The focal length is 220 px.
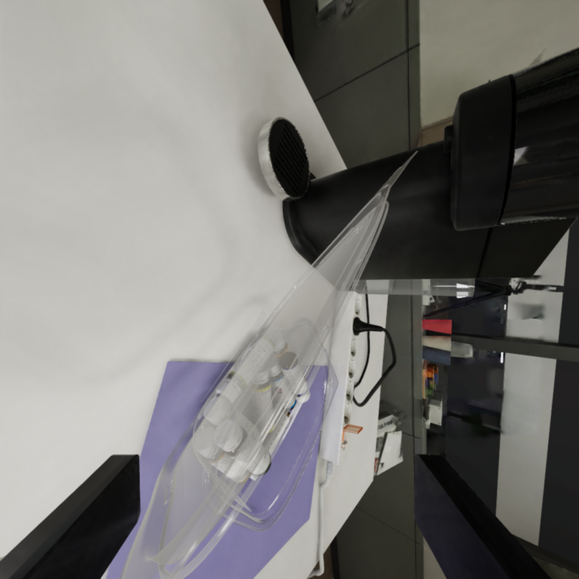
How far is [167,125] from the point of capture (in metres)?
0.19

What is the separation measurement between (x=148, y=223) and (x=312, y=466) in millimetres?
459

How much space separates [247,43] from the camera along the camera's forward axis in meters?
0.26

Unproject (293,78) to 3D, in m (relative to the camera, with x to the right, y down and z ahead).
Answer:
(0.006, -0.317, 0.337)

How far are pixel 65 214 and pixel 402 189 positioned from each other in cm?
28.9

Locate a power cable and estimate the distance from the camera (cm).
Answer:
[316, 573], 41.7 cm

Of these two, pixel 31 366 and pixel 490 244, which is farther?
pixel 490 244

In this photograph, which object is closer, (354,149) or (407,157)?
(407,157)

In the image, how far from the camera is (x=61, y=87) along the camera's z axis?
138mm

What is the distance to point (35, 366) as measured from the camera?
131mm

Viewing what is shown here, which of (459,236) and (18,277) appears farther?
(459,236)

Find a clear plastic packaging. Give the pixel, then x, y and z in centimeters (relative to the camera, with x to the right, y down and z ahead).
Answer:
[243,394], at (-1.9, 4.4, 9.3)

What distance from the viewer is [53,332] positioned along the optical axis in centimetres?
13.7

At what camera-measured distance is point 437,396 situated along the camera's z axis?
158.8 centimetres

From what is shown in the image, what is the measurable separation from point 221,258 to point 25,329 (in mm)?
146

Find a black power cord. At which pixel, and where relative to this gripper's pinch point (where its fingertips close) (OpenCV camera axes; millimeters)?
(374,389), offset (146, 106, 291)

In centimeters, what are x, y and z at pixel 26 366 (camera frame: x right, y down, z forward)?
(-15.0, 4.4, 12.8)

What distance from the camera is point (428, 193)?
232 mm

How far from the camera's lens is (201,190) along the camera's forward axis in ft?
0.71

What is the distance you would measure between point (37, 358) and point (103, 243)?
0.08 m
